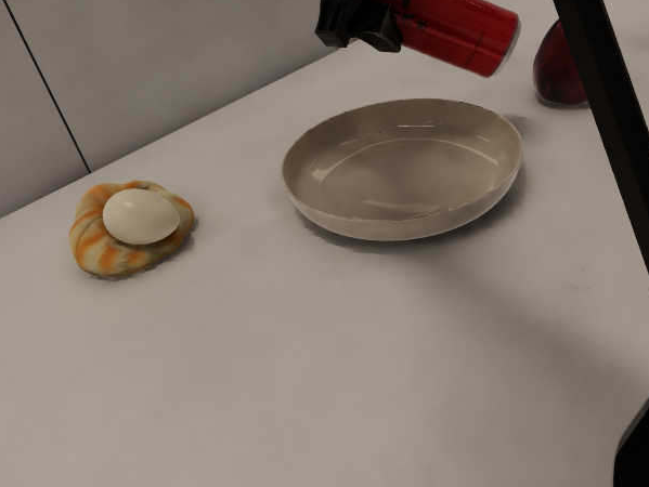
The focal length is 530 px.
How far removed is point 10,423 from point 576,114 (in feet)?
1.810

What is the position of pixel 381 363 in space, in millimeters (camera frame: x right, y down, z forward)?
(36, 75, 334)

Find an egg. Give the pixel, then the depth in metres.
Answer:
(128, 209), 0.427 metres

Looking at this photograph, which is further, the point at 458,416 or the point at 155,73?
the point at 155,73

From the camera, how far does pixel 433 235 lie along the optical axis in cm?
42.4

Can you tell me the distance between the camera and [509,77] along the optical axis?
0.626 m

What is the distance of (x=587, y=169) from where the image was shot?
1.502ft

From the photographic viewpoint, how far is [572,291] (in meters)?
0.353

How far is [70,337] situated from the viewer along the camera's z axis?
0.402 metres

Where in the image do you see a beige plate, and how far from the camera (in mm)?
[350, 189], 488 mm

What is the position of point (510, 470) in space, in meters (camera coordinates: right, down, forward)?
(0.094, 0.115, 0.268)

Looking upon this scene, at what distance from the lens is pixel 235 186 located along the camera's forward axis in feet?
1.761

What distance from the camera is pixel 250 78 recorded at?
0.717 m

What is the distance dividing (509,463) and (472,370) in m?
0.060

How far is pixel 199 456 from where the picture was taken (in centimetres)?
30.3

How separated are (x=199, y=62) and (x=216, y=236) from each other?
0.292 metres

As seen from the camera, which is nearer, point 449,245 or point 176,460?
point 176,460

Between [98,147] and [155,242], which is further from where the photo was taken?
[98,147]

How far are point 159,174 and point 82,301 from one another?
0.196 metres
